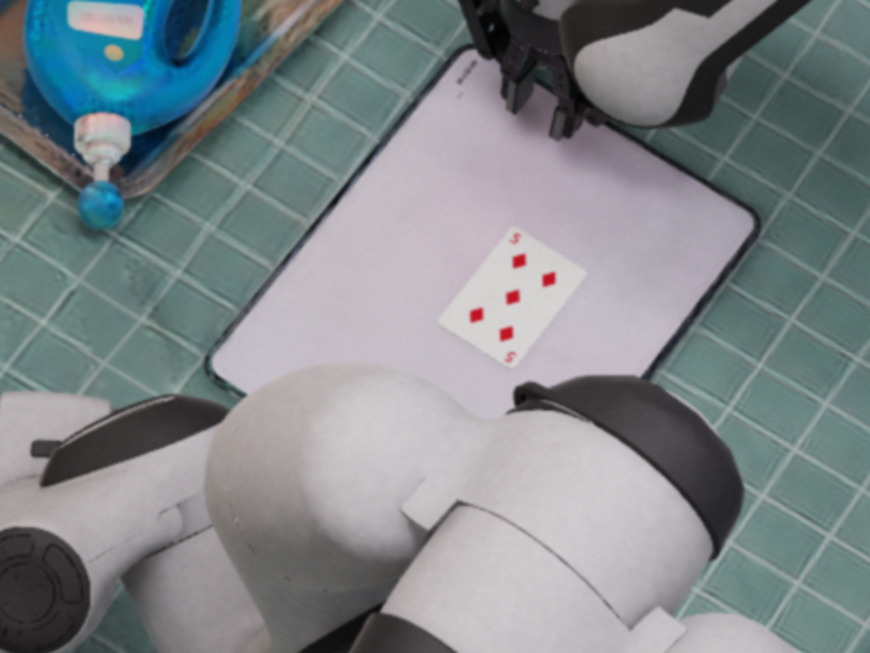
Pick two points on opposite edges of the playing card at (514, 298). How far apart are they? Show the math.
Real size ≈ 5.6 cm
Edge pixels: (477, 270), (548, 325)
Size in the image = √((548 − 477)² + (325 − 270)²) = 90 px
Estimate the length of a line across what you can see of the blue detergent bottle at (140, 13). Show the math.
Real size ≈ 13.5 cm
Edge pixels: (26, 7), (240, 19)
Size in the image = √((240 − 26)² + (19 − 7)²) = 214 px
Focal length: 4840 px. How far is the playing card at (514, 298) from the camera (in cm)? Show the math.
Distance = focal length × real size / size in the image = 4840 × 5.6 / 90 = 301.2 cm
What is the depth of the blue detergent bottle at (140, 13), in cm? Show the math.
Distance = focal length × real size / size in the image = 4840 × 13.5 / 214 = 305.3 cm
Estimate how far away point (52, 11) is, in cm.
300.5
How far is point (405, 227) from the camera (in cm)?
300.9
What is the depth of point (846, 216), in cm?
303.9
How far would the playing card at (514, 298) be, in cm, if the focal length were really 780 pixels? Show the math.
Distance = focal length × real size / size in the image = 780 × 5.6 / 90 = 48.5 cm
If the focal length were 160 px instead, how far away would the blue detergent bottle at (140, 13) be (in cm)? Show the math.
Distance = focal length × real size / size in the image = 160 × 13.5 / 214 = 10.1 cm
